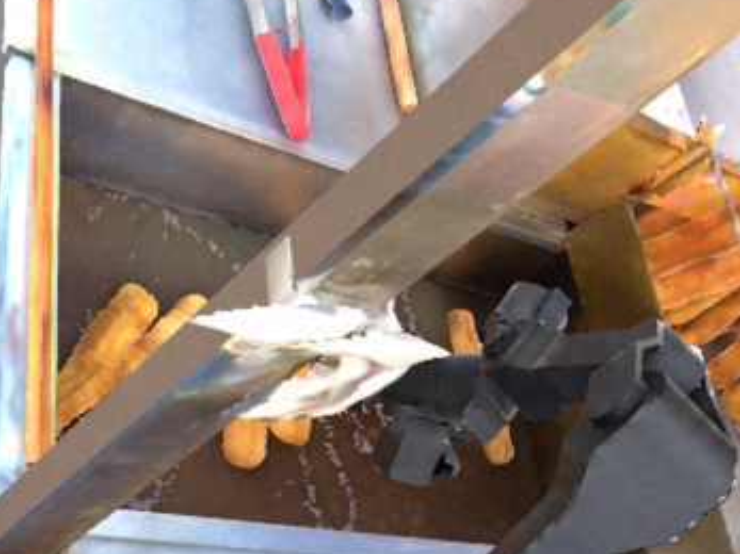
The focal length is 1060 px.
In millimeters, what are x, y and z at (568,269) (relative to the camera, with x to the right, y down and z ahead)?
(240, -9, 1277)

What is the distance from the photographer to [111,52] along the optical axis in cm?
97.5

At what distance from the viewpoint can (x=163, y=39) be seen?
3.366 feet

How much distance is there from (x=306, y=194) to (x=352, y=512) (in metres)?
0.334

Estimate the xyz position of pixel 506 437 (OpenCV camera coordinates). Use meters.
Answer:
(0.161, 0.190, 1.241)

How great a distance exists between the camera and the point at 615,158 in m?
1.219

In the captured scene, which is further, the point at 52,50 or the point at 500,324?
the point at 52,50

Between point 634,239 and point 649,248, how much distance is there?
75mm

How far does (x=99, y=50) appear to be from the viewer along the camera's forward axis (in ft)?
3.172

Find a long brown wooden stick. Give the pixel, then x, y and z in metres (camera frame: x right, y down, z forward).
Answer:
[39, 433], at (-0.227, 0.108, 0.732)

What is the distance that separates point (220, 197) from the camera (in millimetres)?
1113

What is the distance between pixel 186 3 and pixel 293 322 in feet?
2.354

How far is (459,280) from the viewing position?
1.329 m

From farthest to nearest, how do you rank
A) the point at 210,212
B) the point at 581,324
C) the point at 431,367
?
the point at 581,324 > the point at 210,212 > the point at 431,367

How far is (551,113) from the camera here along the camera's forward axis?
0.370 m

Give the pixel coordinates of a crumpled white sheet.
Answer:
[376,335]

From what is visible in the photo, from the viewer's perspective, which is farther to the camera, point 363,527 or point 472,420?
point 363,527

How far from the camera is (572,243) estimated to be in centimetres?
128.0

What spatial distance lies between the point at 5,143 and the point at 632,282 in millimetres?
683
